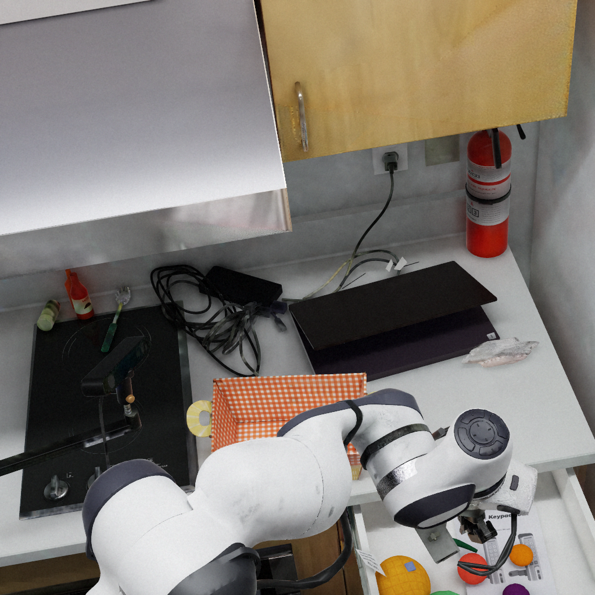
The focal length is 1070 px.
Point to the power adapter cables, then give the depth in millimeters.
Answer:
(229, 287), 2162 millimeters

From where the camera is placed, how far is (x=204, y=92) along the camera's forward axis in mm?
1413

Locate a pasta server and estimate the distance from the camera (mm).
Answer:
(121, 301), 2187 mm

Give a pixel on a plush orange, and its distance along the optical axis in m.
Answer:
[521, 550], 1.836 m

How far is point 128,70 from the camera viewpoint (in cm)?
142.1

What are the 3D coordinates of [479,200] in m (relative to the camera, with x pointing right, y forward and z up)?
(0.355, 2.074, 0.188)

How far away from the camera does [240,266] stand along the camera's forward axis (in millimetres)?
2225

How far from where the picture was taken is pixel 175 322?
2.11 metres

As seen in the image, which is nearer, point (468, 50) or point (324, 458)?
point (324, 458)

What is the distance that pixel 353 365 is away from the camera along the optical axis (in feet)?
6.51

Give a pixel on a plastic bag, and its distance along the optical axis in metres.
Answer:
[480, 354], 1.960 metres

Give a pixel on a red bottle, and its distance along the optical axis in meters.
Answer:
(81,295), 2.127 meters

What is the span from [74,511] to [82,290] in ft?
1.60

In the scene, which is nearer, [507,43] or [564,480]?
[507,43]

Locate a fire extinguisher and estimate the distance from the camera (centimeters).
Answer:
(482, 146), 200.5 centimeters

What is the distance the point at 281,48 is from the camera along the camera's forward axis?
4.978 ft

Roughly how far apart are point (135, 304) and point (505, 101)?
91.2 cm

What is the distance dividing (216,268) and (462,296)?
1.737 ft

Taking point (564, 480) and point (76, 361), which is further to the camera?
point (76, 361)

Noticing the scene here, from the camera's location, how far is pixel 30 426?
1.97 meters

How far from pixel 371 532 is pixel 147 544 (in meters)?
0.95

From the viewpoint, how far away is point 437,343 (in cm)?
200.3

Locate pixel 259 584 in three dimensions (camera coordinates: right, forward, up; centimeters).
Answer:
(-4.8, 133.0, -35.8)
